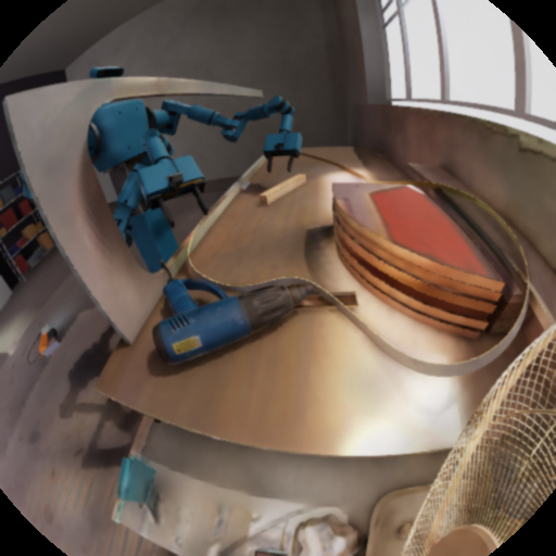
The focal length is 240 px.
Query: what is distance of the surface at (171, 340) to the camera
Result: around 0.320 metres
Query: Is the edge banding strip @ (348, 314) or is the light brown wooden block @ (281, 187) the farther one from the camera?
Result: the light brown wooden block
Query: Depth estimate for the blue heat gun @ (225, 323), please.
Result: around 0.341 metres
